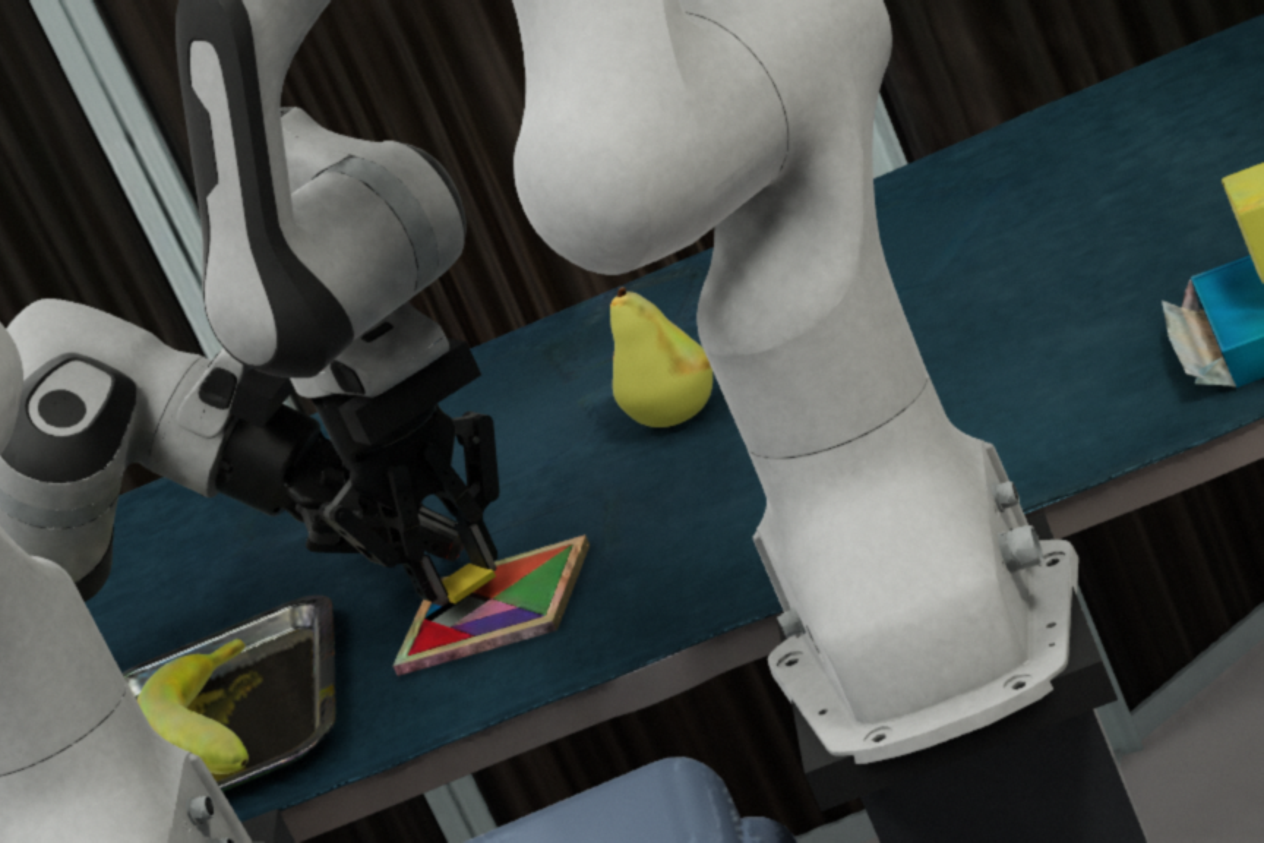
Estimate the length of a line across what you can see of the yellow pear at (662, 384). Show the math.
True span ≈ 8.4 cm
Endpoints: (659, 312), (664, 427)
Span in the image = sqrt((664 - 659)^2 + (427 - 312)^2) = 115 px
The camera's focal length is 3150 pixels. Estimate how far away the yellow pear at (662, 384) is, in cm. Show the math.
Depth = focal length * true span / span in the image = 3150 * 8.4 / 115 = 230.1 cm
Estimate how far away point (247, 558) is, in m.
2.420
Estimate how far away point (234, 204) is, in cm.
187.4
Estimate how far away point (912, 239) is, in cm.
244.1
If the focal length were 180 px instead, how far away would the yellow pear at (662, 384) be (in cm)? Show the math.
Depth = focal length * true span / span in the image = 180 * 8.4 / 115 = 13.1 cm
